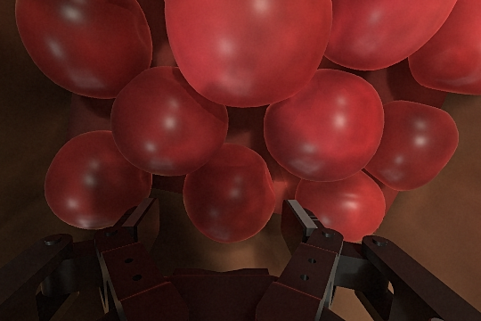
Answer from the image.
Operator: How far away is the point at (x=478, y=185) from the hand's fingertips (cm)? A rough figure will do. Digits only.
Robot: 16
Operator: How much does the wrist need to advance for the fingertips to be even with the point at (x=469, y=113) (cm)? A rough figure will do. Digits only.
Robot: 3
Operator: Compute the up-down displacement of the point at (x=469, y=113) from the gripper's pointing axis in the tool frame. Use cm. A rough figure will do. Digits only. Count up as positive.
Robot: 6
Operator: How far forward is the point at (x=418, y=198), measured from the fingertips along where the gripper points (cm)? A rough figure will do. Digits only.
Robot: 4
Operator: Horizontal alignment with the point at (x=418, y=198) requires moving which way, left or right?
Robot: right
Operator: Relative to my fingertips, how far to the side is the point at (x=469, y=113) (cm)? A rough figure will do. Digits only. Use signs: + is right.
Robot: 17
